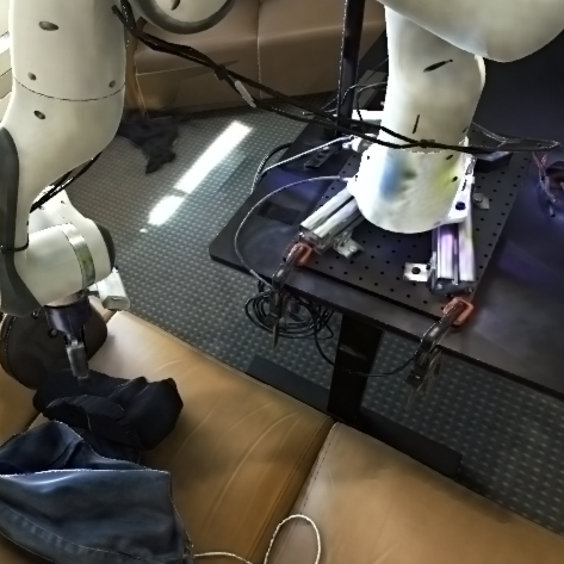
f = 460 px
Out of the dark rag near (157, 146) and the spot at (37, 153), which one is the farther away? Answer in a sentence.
That's the dark rag near (157, 146).
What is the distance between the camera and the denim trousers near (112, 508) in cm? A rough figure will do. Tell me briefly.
Roughly 67 cm.
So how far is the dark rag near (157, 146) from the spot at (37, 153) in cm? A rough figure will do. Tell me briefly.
Close to 188 cm.
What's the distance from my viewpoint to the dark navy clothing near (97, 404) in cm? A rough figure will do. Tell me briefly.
79 cm or so.
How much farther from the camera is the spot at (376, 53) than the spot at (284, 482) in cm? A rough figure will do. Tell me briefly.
Approximately 34 cm.
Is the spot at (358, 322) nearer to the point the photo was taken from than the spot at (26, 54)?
no
